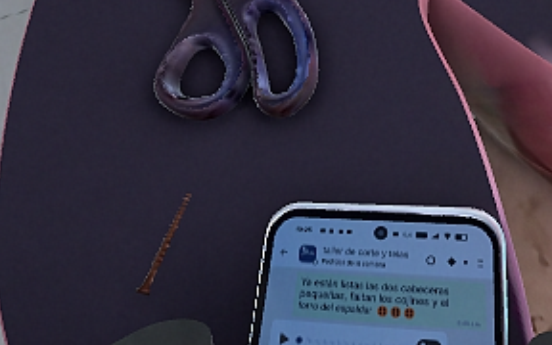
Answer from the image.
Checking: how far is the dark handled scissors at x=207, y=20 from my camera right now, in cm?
21.8 cm
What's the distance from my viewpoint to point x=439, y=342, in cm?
9.7 cm
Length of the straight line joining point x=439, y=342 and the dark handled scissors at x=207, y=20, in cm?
19.3 cm
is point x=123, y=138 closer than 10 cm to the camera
no
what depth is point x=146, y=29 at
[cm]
23.8 cm
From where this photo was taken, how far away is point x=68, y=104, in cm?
23.2 cm
